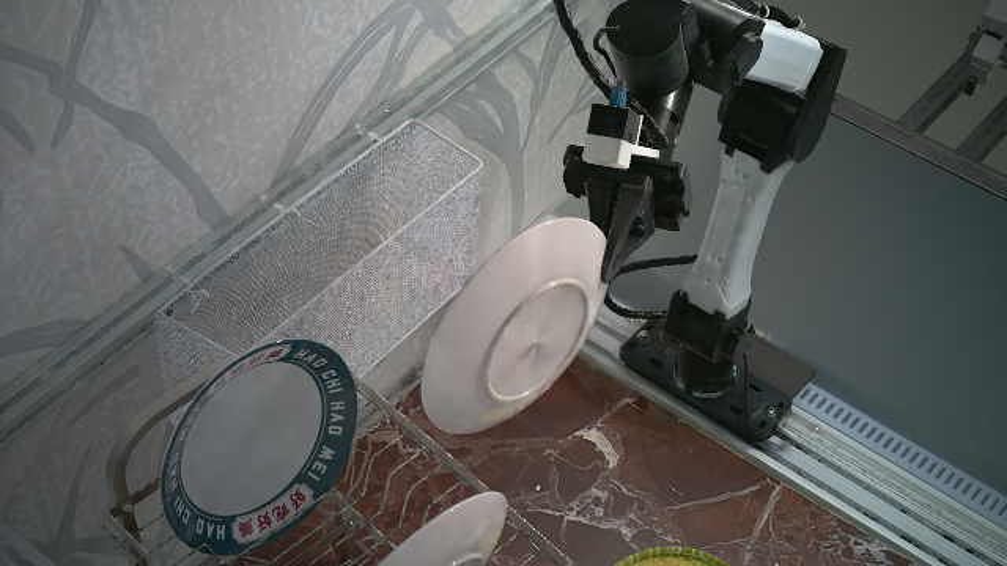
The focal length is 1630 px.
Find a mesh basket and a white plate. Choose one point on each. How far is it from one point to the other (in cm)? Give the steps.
Mesh basket: pixel (395, 338), depth ~ 165.8 cm
White plate: pixel (479, 378), depth ~ 124.9 cm
Difference in the image plane ~ 9.3 cm
Depth difference = 165.8 - 124.9 = 40.9 cm
Straight-line distance = sqrt(difference in the image plane**2 + depth difference**2) = sqrt(9.3**2 + 40.9**2) = 41.9 cm
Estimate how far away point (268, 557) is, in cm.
171.5
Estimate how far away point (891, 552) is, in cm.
173.3
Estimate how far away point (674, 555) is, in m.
1.703
